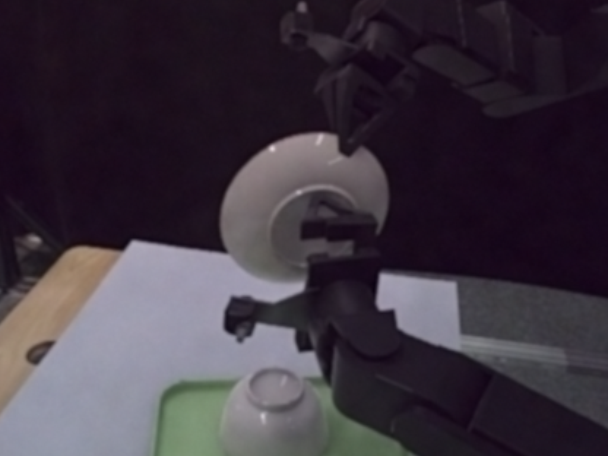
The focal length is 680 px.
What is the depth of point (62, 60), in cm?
188.1
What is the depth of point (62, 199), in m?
2.14
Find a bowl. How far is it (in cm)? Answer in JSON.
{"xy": [297, 433], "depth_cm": 66.5}
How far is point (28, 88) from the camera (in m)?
2.01
